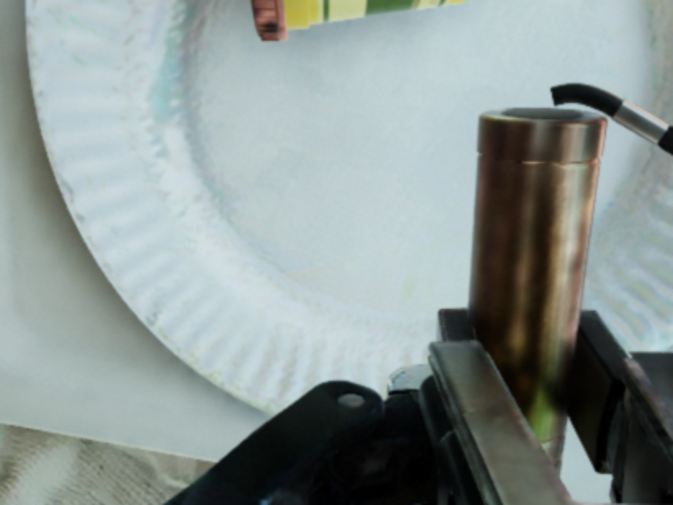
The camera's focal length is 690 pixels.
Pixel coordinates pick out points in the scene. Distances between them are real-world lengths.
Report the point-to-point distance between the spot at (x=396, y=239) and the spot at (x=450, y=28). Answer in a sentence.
From the spot at (x=396, y=239) to the spot at (x=450, y=28) it is 66 mm.

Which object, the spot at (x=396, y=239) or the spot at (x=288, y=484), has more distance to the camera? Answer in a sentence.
Between the spot at (x=288, y=484) and the spot at (x=396, y=239), the one that lies farther from the camera is the spot at (x=396, y=239).

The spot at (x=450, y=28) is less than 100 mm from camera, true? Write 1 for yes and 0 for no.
0

